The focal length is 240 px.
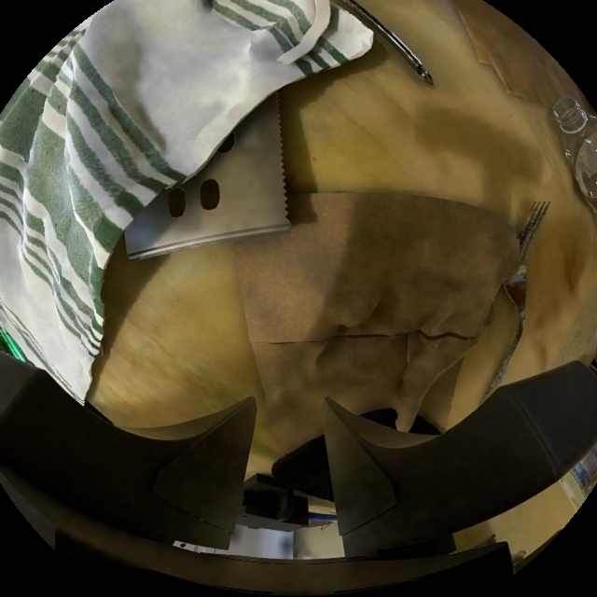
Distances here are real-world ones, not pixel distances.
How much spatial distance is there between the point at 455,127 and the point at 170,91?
15.2 cm

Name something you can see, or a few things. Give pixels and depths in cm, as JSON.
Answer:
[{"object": "fork", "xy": [517, 297], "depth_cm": 12.2}, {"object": "screwdriver", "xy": [411, 62], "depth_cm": 7.3}, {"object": "brown paper", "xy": [400, 315], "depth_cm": 13.1}]

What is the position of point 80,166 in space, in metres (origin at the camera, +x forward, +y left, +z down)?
(0.060, 0.090, -0.055)

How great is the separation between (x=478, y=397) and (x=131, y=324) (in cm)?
29.4

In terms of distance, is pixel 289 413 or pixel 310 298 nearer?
pixel 310 298

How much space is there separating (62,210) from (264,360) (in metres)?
0.174

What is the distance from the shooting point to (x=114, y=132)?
0.064m

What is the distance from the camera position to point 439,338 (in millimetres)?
126

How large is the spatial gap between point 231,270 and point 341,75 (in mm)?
124

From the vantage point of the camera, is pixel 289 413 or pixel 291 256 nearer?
pixel 291 256

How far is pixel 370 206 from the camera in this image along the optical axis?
0.109 metres

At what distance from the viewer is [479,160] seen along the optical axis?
9.9cm

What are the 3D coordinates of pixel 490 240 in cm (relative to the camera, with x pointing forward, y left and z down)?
(10.4, -10.9, -3.3)

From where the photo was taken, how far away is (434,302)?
0.414 ft

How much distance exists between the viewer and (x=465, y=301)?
11.5cm

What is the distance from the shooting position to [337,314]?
0.126m

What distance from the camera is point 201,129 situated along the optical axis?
0.268ft

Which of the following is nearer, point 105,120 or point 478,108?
point 105,120
